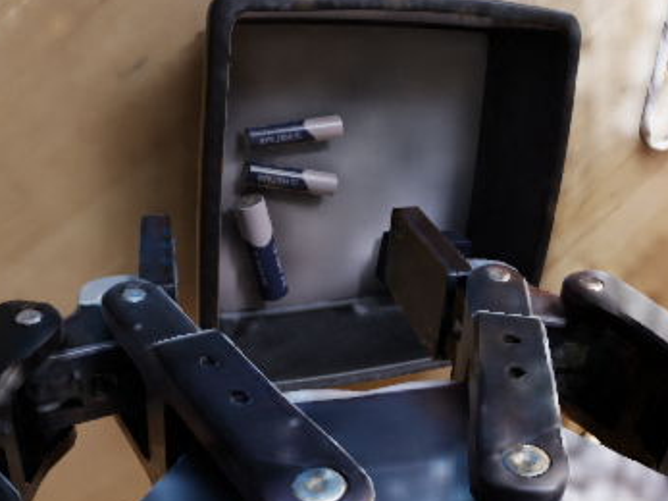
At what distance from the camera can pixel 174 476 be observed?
8.4 cm

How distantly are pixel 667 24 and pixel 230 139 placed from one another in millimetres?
273

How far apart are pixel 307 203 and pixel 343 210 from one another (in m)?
0.020

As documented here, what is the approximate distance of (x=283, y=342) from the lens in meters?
0.324

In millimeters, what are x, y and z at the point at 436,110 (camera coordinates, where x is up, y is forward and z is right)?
(66, 334, 51)

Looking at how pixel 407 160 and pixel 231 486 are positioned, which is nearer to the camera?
pixel 231 486

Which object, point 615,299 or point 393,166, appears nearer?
point 615,299

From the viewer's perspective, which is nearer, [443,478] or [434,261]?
[443,478]

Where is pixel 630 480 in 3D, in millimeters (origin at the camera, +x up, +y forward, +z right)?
(-31, 87, 41)

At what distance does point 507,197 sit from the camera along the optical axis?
346 millimetres

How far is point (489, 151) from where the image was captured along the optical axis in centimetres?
35.0

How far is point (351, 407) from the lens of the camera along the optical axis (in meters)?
0.099

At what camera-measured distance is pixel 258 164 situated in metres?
0.299

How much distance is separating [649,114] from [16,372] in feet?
1.287

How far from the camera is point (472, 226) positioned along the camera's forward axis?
37.0 centimetres

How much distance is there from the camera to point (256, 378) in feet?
0.301

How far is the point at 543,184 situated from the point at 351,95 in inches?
3.95
